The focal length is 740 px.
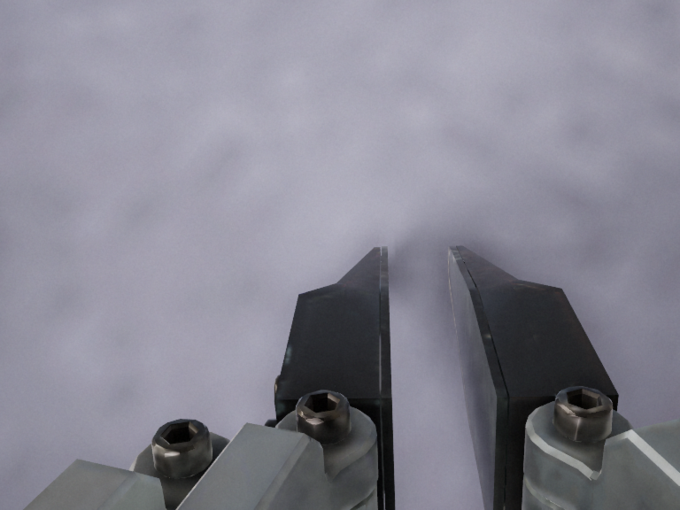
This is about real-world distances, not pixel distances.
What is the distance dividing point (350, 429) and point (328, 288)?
3.7cm

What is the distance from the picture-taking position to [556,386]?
7.9 cm

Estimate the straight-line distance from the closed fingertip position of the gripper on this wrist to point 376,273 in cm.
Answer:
2.6

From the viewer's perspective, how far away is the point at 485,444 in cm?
8.8

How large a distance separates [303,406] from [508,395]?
2.3cm

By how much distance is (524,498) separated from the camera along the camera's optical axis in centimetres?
7.3

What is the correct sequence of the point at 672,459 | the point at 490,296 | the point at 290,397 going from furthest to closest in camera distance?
the point at 490,296 > the point at 290,397 > the point at 672,459

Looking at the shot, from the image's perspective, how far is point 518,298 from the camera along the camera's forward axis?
0.098 metres

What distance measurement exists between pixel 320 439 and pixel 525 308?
0.039 metres

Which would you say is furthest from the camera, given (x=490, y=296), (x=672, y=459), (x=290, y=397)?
(x=490, y=296)

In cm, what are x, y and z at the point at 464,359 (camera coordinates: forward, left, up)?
(11.1, -1.9, -1.5)

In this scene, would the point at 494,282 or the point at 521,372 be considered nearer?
the point at 521,372

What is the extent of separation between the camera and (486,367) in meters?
0.085

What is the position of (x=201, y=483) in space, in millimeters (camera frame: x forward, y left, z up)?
(54, 10, -17)

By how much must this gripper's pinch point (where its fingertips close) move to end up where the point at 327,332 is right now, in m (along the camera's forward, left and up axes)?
(-0.046, 0.016, -0.009)

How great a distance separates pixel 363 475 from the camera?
0.226ft

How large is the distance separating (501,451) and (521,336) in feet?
0.050

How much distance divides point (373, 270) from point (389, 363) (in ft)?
0.105

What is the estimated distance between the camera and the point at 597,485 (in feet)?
0.206

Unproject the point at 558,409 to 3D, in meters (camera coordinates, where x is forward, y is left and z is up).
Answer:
(0.068, -0.020, -0.014)

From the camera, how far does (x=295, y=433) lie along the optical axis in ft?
0.194

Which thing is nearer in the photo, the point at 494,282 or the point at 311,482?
the point at 311,482

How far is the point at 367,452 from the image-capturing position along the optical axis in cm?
6.8

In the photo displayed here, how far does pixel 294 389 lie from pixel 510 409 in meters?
0.023
